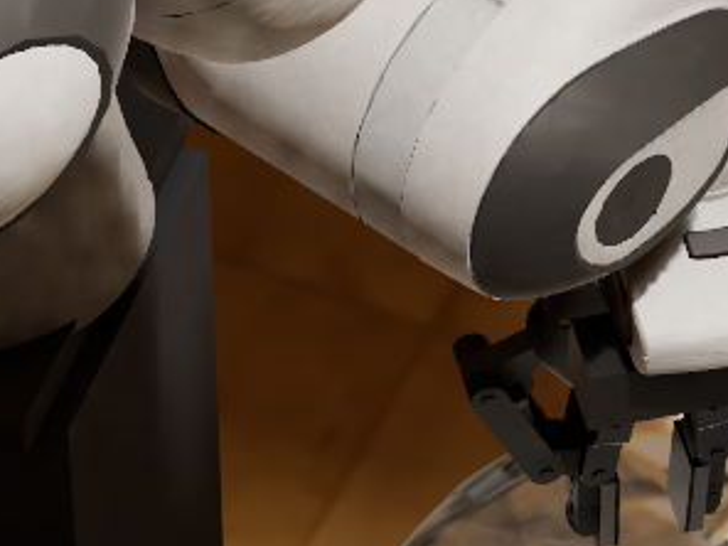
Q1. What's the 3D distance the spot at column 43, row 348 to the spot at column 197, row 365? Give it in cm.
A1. approx. 16 cm

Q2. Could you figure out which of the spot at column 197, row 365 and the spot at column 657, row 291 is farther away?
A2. the spot at column 197, row 365

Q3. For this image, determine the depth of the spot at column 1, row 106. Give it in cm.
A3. approx. 133 cm

